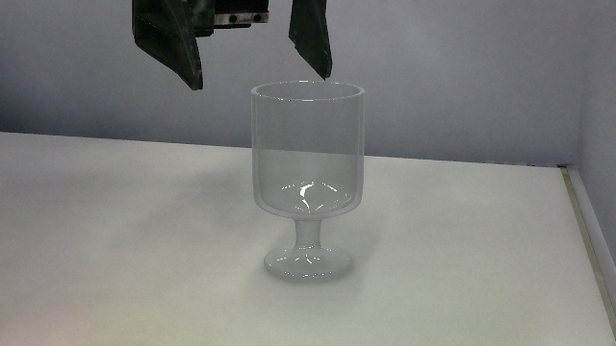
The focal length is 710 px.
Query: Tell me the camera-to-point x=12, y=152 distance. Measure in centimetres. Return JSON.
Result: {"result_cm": 73}
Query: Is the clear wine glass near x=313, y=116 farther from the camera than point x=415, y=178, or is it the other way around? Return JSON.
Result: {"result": "point x=415, y=178"}
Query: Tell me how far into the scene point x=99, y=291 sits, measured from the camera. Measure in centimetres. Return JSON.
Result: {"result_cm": 42}
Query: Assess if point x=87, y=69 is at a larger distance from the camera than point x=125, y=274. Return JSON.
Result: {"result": true}
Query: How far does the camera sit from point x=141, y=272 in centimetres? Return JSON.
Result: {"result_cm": 45}
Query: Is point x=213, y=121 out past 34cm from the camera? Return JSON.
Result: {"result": true}
